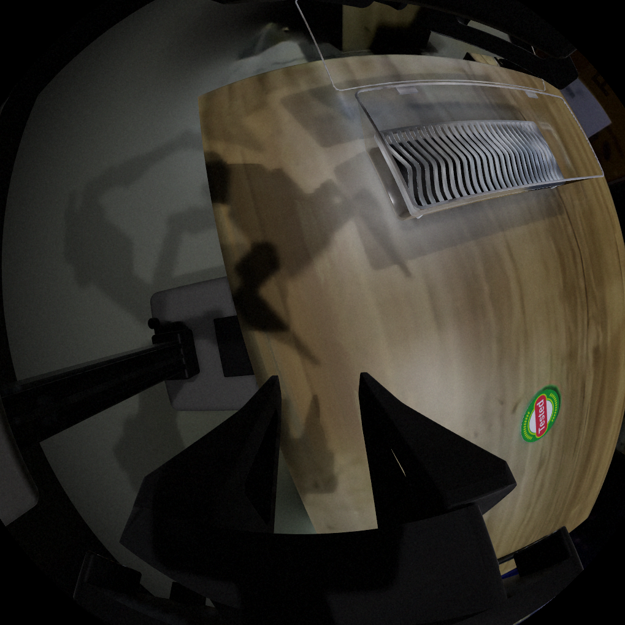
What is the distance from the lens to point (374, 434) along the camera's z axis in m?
0.093

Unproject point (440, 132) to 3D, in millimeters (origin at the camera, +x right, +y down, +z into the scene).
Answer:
(121, -172, 182)

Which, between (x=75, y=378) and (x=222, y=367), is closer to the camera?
(x=75, y=378)

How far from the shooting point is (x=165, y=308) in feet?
2.710

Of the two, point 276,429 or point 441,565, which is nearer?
point 441,565

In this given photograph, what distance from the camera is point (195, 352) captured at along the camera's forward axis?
81.4cm

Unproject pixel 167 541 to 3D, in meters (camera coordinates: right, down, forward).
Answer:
(-0.026, 0.042, 0.028)

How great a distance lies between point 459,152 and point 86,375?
663mm

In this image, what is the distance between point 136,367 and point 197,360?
0.980ft

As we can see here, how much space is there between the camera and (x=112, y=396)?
0.416 meters

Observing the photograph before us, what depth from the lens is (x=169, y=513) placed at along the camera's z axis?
1.28 inches

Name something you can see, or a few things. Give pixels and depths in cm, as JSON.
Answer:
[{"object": "slotted tray insert", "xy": [541, 141], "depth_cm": 17.1}]

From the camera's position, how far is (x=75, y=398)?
1.027ft

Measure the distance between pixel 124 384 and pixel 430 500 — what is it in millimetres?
648

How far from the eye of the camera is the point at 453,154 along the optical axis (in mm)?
183

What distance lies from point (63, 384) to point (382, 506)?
0.522 meters

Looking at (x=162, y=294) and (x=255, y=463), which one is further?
(x=162, y=294)

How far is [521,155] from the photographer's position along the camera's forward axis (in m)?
0.176
